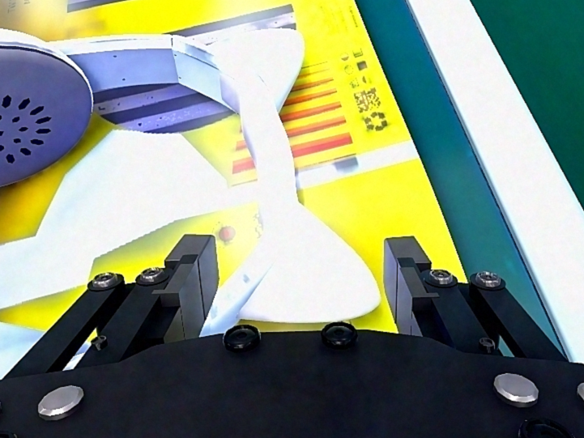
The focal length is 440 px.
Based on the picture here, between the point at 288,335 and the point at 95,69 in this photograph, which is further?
the point at 95,69

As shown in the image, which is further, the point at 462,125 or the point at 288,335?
the point at 462,125

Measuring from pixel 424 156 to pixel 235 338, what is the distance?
20.4 centimetres

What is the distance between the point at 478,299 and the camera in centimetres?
9.3

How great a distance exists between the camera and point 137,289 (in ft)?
0.31

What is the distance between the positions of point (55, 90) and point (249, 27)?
0.13 meters

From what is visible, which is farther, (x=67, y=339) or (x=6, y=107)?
(x=6, y=107)

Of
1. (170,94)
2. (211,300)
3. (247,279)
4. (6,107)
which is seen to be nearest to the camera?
(211,300)

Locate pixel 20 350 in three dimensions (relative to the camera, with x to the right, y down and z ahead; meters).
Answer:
(-0.092, 0.044, 0.156)

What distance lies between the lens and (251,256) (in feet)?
0.63

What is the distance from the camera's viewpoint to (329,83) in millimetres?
269

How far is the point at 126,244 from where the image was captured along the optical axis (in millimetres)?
241

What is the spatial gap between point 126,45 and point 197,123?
0.06m

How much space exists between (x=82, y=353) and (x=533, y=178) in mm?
234

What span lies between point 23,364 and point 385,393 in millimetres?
57

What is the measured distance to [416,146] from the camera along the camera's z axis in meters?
0.25

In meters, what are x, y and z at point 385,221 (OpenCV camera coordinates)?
(0.049, 0.001, 0.232)

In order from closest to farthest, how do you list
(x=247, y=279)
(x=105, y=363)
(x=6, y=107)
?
1. (x=105, y=363)
2. (x=247, y=279)
3. (x=6, y=107)

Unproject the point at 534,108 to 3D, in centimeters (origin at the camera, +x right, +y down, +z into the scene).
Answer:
(14.7, -6.7, 25.8)

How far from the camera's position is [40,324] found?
22.8cm

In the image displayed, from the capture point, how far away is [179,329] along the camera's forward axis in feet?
0.30

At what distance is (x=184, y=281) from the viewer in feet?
0.32

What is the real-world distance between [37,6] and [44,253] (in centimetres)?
19.4
